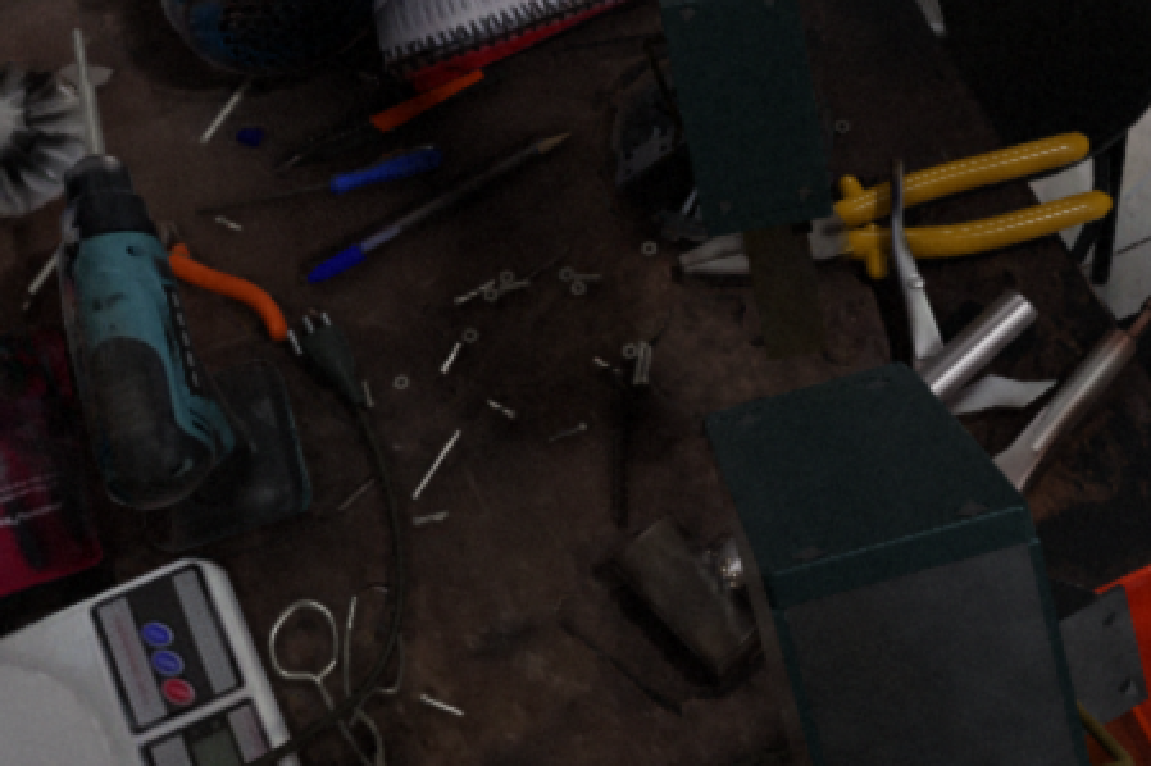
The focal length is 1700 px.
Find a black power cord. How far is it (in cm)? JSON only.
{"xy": [331, 367], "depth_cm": 83.4}
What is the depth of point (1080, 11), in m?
1.230
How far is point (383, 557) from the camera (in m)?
0.807
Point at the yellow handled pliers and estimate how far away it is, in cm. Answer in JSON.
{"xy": [1001, 236], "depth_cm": 81.9}
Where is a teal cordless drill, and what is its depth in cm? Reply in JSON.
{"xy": [188, 477], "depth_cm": 68.2}
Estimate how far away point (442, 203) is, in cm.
87.7
